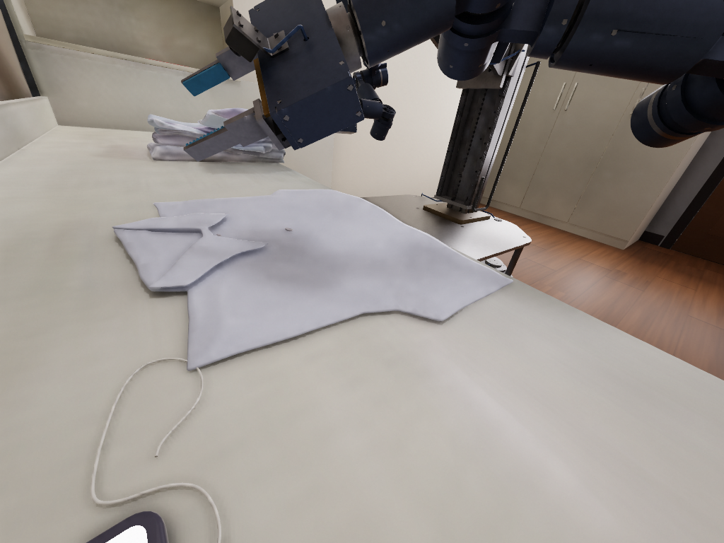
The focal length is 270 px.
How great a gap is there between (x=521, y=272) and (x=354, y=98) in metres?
1.674

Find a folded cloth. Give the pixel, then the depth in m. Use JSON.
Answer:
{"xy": [173, 126], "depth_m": 0.712}

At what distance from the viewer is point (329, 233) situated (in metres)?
0.409

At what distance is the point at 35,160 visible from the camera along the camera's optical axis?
1.920 feet

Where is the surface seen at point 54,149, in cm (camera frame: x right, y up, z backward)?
(-79.5, 31.6, -69.7)

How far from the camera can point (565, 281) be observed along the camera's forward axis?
157.1cm

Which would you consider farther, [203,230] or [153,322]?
[203,230]

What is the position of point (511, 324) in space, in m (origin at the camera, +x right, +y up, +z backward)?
(0.155, -0.054, -0.278)

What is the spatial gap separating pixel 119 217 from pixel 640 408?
616 millimetres

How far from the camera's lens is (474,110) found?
0.837 m

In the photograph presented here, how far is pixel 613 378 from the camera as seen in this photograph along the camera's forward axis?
0.750 ft

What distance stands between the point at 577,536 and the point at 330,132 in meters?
0.317

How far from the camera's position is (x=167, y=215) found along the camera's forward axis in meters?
0.403

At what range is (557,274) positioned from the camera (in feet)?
5.365

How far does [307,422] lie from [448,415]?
9.3 cm

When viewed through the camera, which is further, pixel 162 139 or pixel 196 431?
pixel 162 139

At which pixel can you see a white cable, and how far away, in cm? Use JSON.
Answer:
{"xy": [93, 477], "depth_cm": 12.7}

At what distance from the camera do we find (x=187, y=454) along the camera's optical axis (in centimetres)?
14.2

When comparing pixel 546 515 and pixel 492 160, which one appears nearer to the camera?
pixel 546 515
